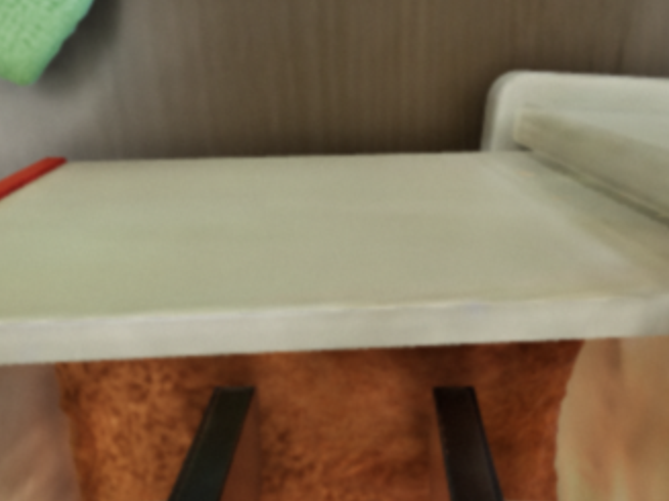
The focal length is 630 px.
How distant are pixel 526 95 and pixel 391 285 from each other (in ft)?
0.305

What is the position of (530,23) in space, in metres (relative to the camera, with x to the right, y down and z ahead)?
(0.048, -0.054, 0.153)

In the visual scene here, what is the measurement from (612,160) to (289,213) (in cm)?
5.6

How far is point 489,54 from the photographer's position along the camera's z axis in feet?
0.507

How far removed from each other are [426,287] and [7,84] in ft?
0.379

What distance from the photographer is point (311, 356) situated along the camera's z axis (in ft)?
0.363

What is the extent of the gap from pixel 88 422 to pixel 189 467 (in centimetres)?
3.8

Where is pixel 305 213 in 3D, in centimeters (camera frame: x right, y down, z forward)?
(-0.4, -0.6, 10.6)

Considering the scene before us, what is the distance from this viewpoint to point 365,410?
11.3 centimetres

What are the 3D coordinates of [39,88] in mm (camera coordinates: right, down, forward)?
(-64, -35, 146)

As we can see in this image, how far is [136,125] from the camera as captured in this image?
15.1cm

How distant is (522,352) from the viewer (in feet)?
0.348

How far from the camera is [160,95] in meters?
0.149

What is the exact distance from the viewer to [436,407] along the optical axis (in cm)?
10.1

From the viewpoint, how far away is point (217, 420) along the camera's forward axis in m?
0.101

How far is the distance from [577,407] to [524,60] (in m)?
0.086

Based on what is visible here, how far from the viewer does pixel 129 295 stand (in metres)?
0.075
